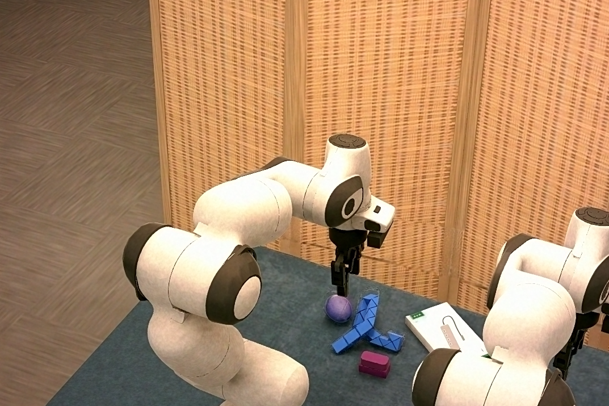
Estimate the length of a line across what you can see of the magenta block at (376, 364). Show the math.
True span ≈ 6.8 cm
Edge pixels: (361, 360), (390, 368)
Span in the image = √((390 - 361)² + (368 - 360)²) = 30 px
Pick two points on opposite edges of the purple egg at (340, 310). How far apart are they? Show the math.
True span ≈ 6.9 cm
Edge pixels: (328, 298), (349, 319)
Span in the image = √((349 - 328)² + (319 - 298)²) = 30 px
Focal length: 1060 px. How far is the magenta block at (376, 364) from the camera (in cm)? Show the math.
Depth = focal length × true span / span in the image = 1060 × 6.8 / 30 = 240.3 cm
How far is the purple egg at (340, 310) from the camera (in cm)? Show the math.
Depth = focal length × true span / span in the image = 1060 × 6.9 / 30 = 243.8 cm
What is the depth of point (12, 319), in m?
3.561
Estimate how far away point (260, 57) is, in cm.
281.6
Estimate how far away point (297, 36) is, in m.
2.707
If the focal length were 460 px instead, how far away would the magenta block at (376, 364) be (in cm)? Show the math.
Depth = focal length × true span / span in the image = 460 × 6.8 / 30 = 104.3 cm
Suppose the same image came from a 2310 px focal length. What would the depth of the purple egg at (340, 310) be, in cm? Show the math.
Depth = focal length × true span / span in the image = 2310 × 6.9 / 30 = 531.3 cm
